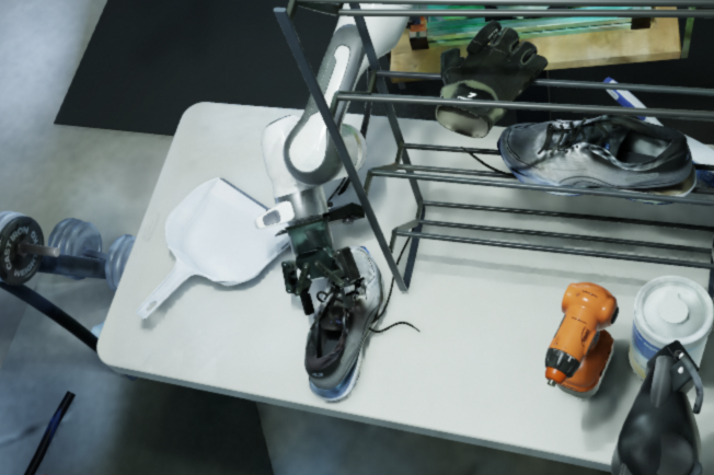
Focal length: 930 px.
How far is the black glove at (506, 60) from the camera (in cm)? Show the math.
Real size: about 15.3 cm
Endpoints: (440, 57), (548, 63)
Apparent size = sqrt((548 - 440)^2 + (63 - 57)^2) = 108 px
Depth = focal length * real size / apparent size = 930 * 15.3 / 108 = 131.8 cm
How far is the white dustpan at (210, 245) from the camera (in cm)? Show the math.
Real size: about 33.0 cm
Endpoints: (137, 313), (258, 201)
Apparent size = sqrt((258 - 137)^2 + (313 - 201)^2) = 165 px
Depth = focal length * real size / apparent size = 930 * 33.0 / 165 = 186.0 cm
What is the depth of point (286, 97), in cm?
306.1
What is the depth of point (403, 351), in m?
1.655
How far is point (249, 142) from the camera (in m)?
1.945
